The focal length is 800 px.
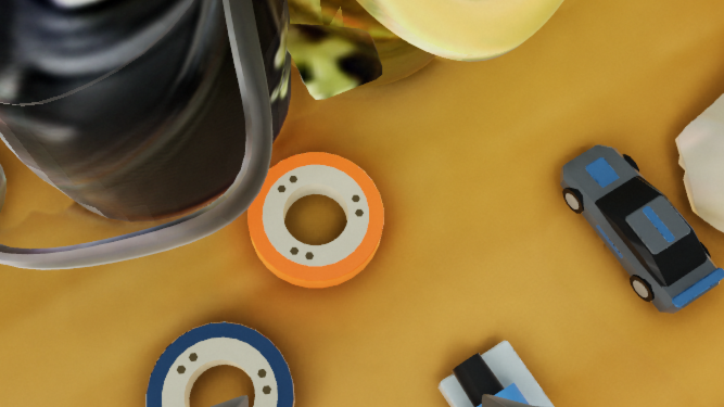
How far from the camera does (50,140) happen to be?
239 millimetres

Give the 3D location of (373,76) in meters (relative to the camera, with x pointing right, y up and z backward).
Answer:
(0.004, 0.044, -0.275)

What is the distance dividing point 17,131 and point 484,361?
0.579ft

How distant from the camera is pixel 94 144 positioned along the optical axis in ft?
0.81

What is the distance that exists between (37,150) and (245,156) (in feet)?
0.27

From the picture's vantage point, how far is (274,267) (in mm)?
302

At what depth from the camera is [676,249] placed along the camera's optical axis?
12.01 inches

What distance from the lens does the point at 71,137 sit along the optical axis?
23.8cm

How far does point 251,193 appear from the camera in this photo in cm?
21.1

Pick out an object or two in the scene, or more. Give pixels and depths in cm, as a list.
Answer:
- black flask [170, 78]: 23.1 cm

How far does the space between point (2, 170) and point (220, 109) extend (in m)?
0.12

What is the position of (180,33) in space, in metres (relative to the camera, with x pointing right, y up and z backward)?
(-0.052, 0.048, -0.223)

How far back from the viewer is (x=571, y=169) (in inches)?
12.68

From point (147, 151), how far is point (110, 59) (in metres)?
0.05

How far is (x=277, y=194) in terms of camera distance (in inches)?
12.23
